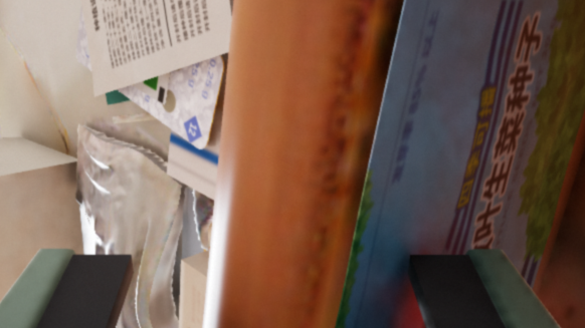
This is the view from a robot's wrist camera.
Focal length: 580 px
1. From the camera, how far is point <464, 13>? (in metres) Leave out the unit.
0.066
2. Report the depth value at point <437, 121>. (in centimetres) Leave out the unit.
6.8
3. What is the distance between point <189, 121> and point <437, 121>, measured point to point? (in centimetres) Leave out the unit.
16.9
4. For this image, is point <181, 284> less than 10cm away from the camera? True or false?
false
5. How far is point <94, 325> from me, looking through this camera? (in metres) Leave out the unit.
0.063
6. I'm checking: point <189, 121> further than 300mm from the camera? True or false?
false
